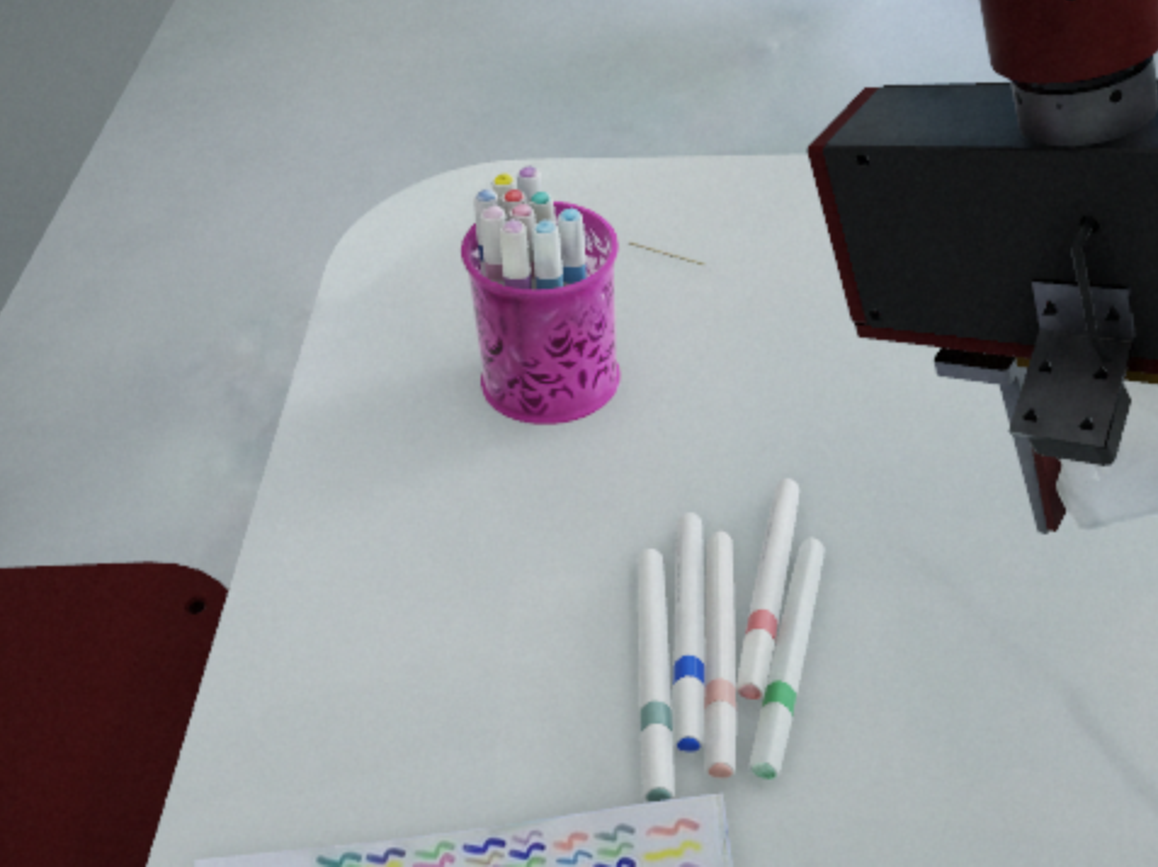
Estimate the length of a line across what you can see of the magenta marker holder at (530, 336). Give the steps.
Real span ~ 7.7 cm
Edges: (475, 325), (613, 304)
Span in the image = sqrt((613 - 475)**2 + (325 - 304)**2) = 140 px
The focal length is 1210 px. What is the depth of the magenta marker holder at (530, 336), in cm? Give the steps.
Distance = focal length * real span / span in the image = 1210 * 7.7 / 140 = 66.5 cm
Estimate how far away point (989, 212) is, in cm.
35.1
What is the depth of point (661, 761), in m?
0.514
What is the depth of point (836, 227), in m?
0.388
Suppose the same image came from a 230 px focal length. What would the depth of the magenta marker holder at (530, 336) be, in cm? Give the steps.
Distance = focal length * real span / span in the image = 230 * 7.7 / 140 = 12.7 cm
